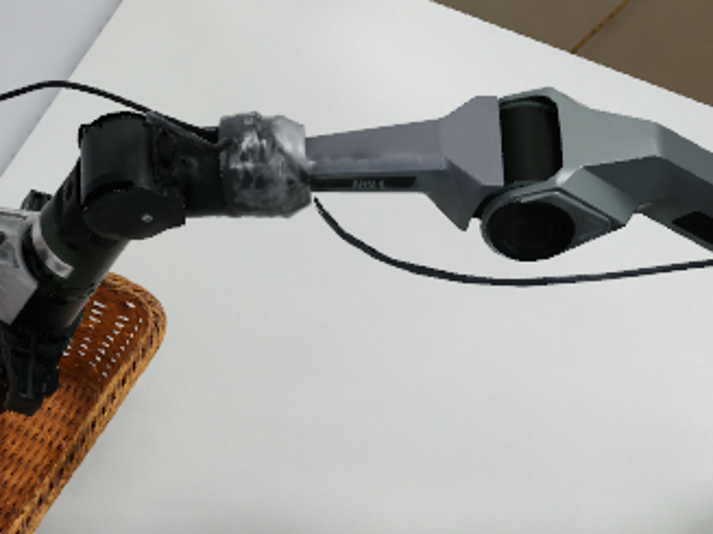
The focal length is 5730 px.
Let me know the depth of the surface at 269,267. 12.9 ft or so.
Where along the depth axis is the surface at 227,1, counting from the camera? I'd say 13.4 ft.
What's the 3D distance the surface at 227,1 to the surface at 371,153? About 1.8 ft apart.
